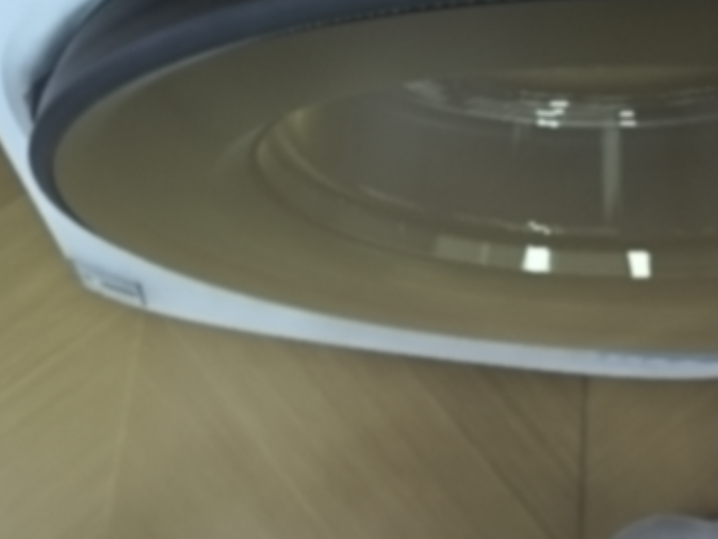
<question>what depth is the point at 606,367 at
Give it in centimeters.</question>
<answer>86.4</answer>
<question>What's the 3D distance the point at 45,301 to the point at 462,528? Give it in centimeters.</question>
<answer>40.4</answer>
<question>Could you estimate how far the point at 173,280 is from the camera? Give it in centimeters.</question>
<answer>71.7</answer>
<question>Say the depth of the point at 45,301. Give it in centimeters.</question>
<answer>88.7</answer>
<question>What's the depth to the point at 371,524? Give it in centimeters.</question>
<answer>88.7</answer>
<question>What's the distance from my viewpoint to the point at 462,528? Give it in centimeters.</question>
<answer>89.6</answer>
<question>Tell me the distance between the camera and the point at 121,495. Give it in centimeters.</question>
<answer>86.2</answer>
<question>Estimate the camera's range to the point at 408,400. Give it in centimeters.</question>
<answer>91.3</answer>
